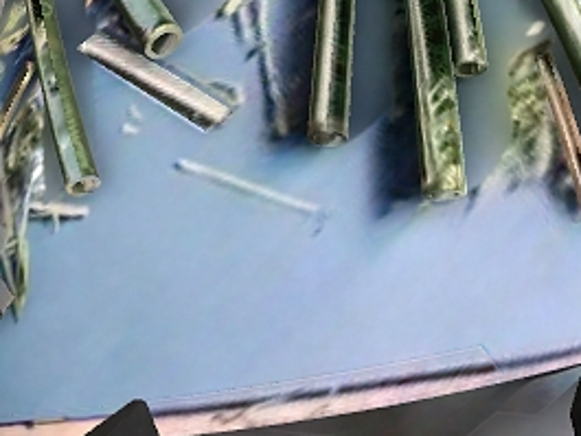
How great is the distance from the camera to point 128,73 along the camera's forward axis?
365 mm

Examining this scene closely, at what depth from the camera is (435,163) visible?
0.300 m

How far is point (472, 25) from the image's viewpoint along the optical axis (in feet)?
1.048

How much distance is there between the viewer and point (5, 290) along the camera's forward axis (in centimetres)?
32.5

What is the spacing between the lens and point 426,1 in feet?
1.078

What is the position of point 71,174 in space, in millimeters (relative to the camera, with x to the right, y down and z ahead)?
(-146, -31, 323)

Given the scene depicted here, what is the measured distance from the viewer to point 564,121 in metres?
0.309

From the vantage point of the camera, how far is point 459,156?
30.2cm

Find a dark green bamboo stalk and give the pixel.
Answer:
(53, 77)

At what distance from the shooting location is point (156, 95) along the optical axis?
35.7 cm
